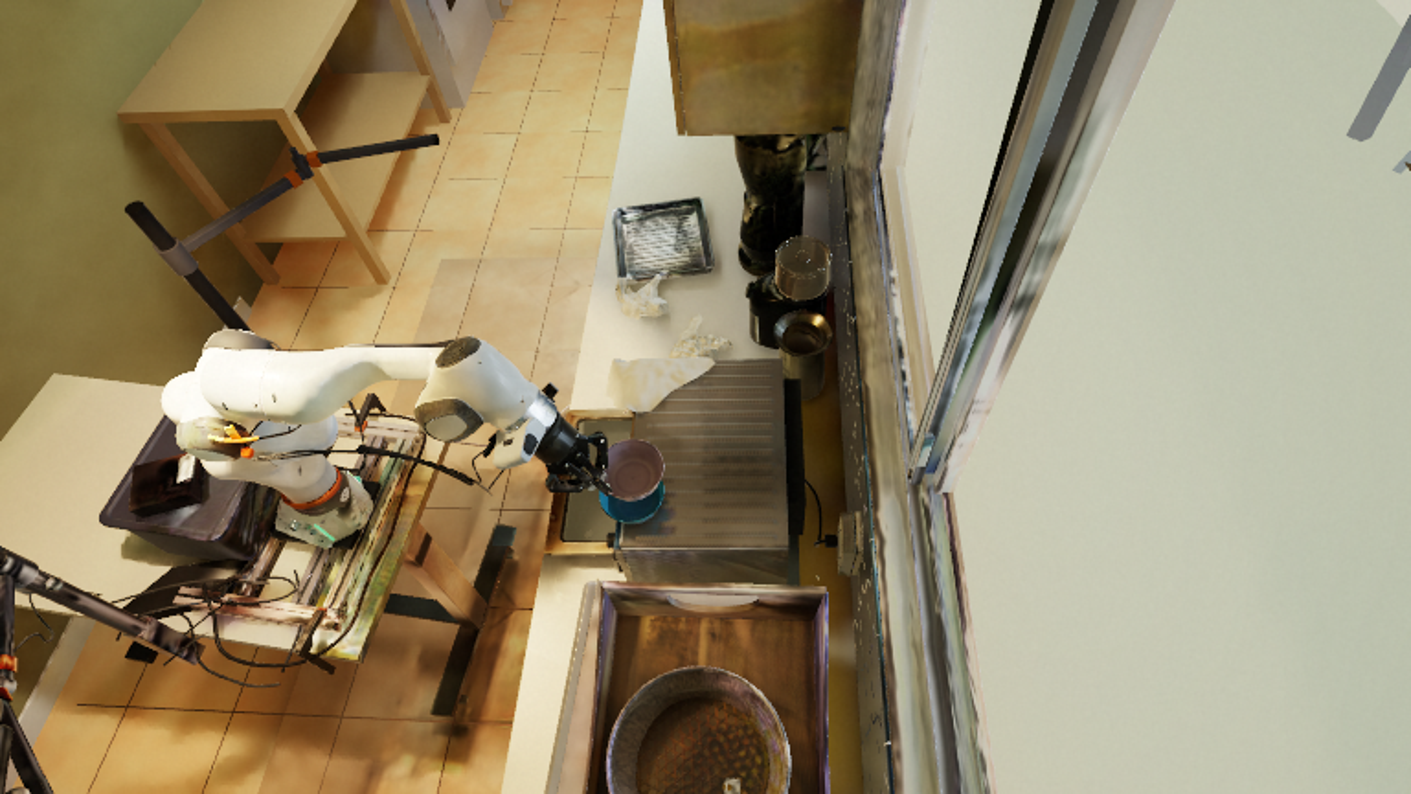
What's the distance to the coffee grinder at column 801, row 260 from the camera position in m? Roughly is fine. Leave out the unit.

1.7

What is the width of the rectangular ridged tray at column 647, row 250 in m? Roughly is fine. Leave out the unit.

0.2

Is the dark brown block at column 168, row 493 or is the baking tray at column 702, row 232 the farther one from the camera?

baking tray

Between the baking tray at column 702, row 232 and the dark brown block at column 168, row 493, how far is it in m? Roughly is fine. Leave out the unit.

1.4

